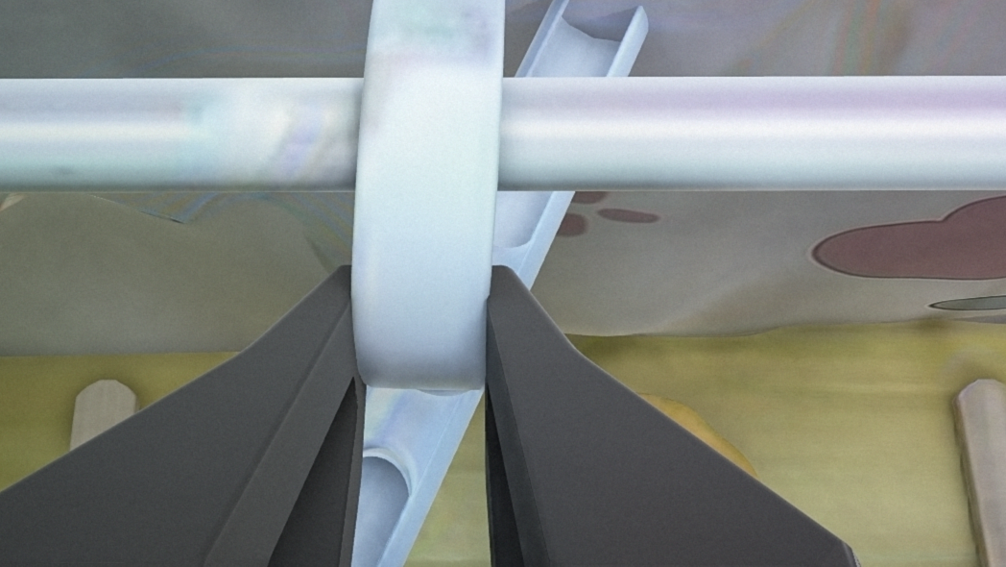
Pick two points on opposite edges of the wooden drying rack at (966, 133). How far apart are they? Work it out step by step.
Actual size ~ 1.3 cm
Edge pixels: (791, 76), (792, 190)
Size in the image = sqrt((792 - 791)**2 + (190 - 76)**2) = 114 px
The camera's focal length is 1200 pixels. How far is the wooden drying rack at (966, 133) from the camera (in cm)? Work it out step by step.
Distance = focal length * actual size / size in the image = 1200 * 1.3 / 114 = 13.7 cm
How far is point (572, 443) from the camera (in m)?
0.090
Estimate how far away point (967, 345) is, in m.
0.592
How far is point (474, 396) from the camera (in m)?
0.213
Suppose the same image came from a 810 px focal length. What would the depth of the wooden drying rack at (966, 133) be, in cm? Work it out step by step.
Distance = focal length * actual size / size in the image = 810 * 1.3 / 114 = 9.2 cm
